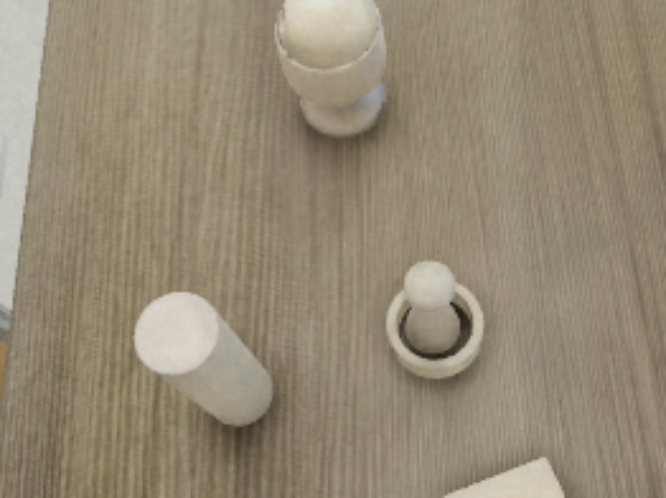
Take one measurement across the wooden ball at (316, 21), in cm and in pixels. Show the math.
True span ≈ 4.1 cm
Edges: (280, 21), (378, 21)
Apparent span = 378 - 280 = 98 px
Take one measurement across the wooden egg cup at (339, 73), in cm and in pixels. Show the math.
True span ≈ 4.3 cm
Edges: (287, 79), (383, 69)
Apparent span = sqrt((383 - 287)^2 + (79 - 69)^2) = 97 px
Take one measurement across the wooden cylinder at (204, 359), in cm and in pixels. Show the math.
True span ≈ 2.8 cm
Edges: (177, 388), (233, 331)
Apparent span = sqrt((233 - 177)^2 + (388 - 331)^2) = 80 px
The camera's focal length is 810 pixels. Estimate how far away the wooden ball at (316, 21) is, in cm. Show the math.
Distance = focal length * true span / apparent span = 810 * 4.1 / 98 = 33.9 cm
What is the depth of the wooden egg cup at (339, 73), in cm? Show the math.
Distance = focal length * true span / apparent span = 810 * 4.3 / 97 = 35.9 cm
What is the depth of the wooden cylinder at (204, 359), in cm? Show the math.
Distance = focal length * true span / apparent span = 810 * 2.8 / 80 = 28.4 cm
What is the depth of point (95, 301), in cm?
38.1
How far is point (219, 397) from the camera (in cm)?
30.5
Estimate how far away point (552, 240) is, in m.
0.371
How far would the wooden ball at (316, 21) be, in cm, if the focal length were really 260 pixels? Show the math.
Distance = focal length * true span / apparent span = 260 * 4.1 / 98 = 10.9 cm
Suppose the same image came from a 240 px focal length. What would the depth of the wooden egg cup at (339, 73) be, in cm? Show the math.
Distance = focal length * true span / apparent span = 240 * 4.3 / 97 = 10.6 cm
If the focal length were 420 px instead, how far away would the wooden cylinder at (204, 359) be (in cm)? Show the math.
Distance = focal length * true span / apparent span = 420 * 2.8 / 80 = 14.7 cm
